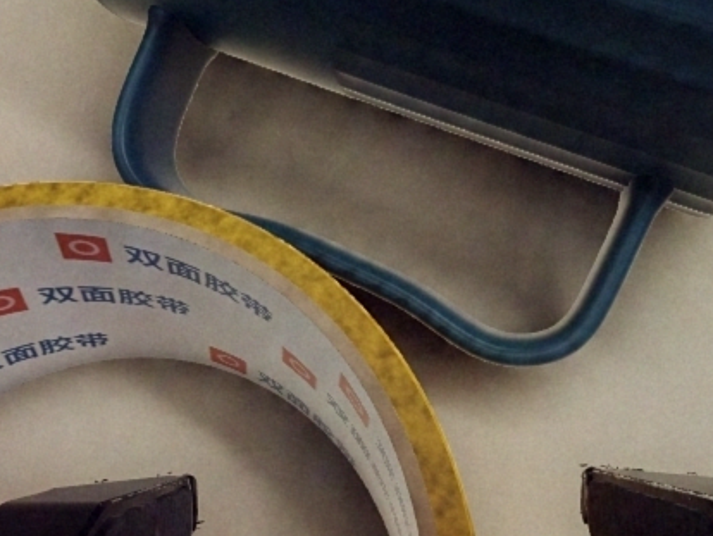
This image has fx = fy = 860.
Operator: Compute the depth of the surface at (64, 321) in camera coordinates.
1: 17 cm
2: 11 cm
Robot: 2
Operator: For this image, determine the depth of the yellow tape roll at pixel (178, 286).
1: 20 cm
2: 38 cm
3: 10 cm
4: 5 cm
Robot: 3
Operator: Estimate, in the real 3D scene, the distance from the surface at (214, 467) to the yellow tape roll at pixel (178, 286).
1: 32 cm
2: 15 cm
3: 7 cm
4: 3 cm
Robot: 4
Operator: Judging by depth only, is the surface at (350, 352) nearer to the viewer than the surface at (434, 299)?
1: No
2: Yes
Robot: 2
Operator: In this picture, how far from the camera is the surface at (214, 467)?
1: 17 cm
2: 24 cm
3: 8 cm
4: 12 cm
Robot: 4
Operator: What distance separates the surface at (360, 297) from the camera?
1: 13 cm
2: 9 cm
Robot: 1
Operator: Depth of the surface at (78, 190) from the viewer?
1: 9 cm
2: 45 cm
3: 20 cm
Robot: 1
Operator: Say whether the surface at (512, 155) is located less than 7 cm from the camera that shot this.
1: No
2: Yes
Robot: 1
